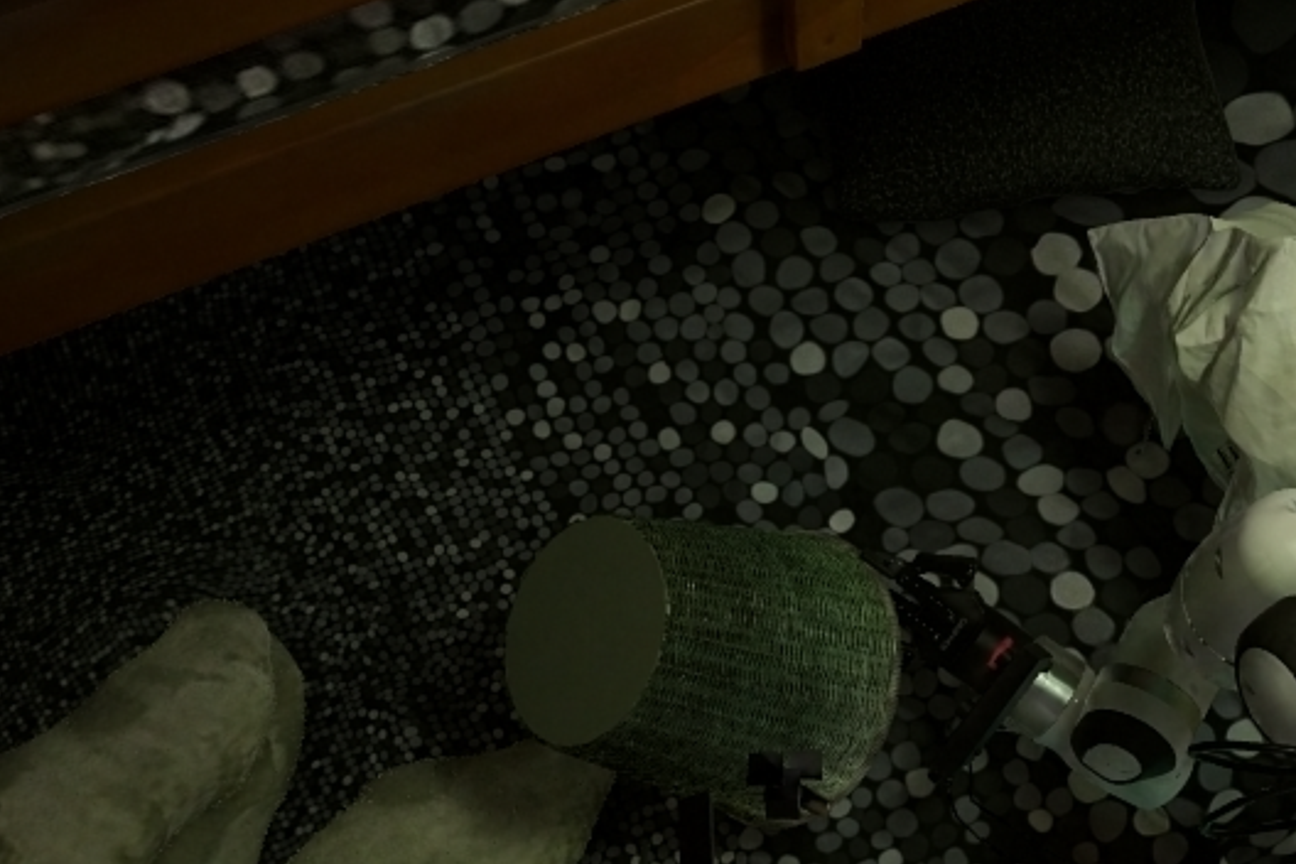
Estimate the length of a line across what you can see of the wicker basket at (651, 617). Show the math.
Real size ≈ 34.6 cm
Opposite edges: (506, 653), (898, 689)
Size in pixels = √((898 − 506)² + (689 − 653)²) = 394 px
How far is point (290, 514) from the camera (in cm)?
150.3
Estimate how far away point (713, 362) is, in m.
1.585
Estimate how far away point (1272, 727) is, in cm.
81.9
